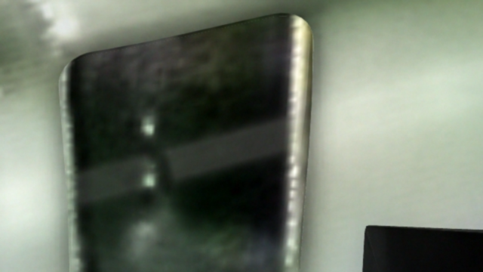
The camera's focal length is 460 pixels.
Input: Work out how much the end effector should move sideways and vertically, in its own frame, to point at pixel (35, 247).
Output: left 0.057 metres, then down 0.019 metres
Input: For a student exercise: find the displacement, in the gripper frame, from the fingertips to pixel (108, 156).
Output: left 0.028 metres, then up 0.015 metres, then forward 0.042 metres
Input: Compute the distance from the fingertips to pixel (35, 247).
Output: 0.077 metres
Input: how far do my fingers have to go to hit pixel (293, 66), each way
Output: right 0.032 metres, then up 0.044 metres, then forward 0.048 metres
